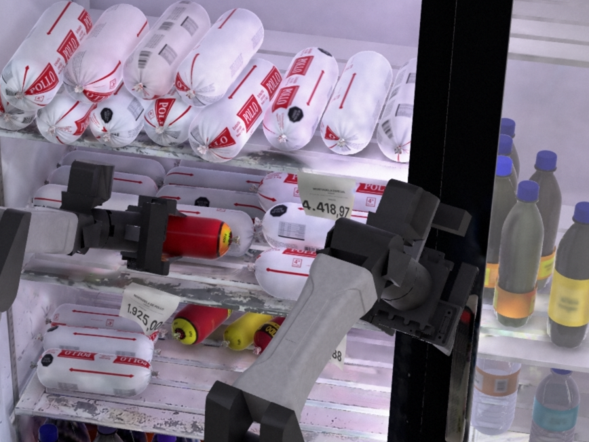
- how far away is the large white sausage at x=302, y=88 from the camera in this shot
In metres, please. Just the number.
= 2.2
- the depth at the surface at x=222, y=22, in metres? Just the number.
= 2.3
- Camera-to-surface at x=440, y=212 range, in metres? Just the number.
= 1.8
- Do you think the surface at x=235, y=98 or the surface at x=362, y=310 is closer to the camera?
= surface at x=362, y=310
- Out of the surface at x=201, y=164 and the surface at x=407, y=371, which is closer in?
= surface at x=407, y=371
